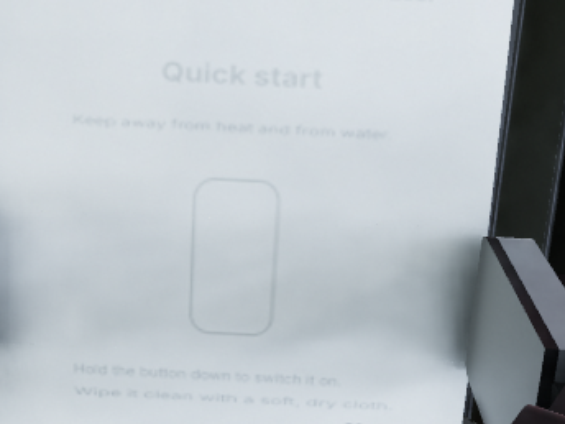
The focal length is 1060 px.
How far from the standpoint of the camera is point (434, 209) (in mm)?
149

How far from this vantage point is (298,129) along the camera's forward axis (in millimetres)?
145

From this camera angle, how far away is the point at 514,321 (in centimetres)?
13.0

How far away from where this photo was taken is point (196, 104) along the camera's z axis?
14.4 centimetres

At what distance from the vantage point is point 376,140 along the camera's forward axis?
14.6 centimetres

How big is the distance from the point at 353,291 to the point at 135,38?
4.7cm

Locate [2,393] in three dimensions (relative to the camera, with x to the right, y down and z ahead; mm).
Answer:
(-42, 27, 158)

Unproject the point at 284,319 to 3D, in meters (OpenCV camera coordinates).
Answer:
(0.000, 0.016, 0.154)

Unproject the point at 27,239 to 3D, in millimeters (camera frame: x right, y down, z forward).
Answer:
(-37, 4, 149)

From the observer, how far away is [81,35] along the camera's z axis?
0.141 meters

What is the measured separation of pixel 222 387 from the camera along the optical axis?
158 mm

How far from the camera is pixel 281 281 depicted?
0.152 meters

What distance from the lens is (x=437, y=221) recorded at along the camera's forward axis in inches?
5.88
